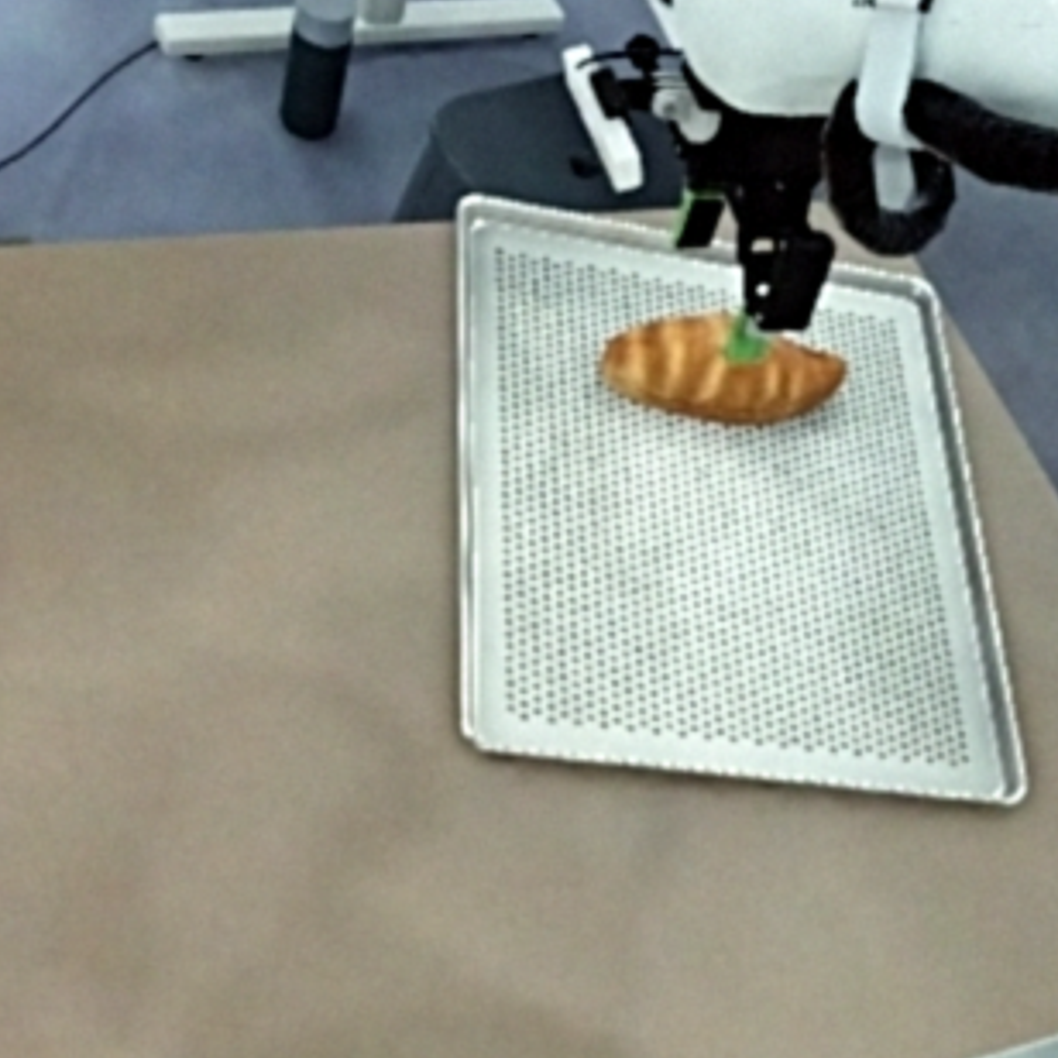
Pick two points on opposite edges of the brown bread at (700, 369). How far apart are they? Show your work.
True size ≈ 15.1 cm
Edge pixels: (601, 369), (847, 369)
Size in pixels = 847 − 601 = 246 px
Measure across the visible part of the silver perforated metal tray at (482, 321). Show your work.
True size ≈ 31.1 cm
Edge pixels: (461, 499), (975, 499)
Size in pixels = 975 − 461 = 514 px
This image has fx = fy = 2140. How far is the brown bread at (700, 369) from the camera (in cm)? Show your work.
Distance = focal length × true size / size in pixels = 2140 × 15.1 / 246 = 131.4 cm
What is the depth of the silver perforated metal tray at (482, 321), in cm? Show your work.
Distance = focal length × true size / size in pixels = 2140 × 31.1 / 514 = 129.5 cm
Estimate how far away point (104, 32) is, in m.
2.593
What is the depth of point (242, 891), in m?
0.989
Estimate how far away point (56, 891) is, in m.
0.959
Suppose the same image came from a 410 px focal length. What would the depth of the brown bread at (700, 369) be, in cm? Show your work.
Distance = focal length × true size / size in pixels = 410 × 15.1 / 246 = 25.2 cm
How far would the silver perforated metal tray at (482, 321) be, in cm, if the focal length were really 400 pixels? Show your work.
Distance = focal length × true size / size in pixels = 400 × 31.1 / 514 = 24.2 cm
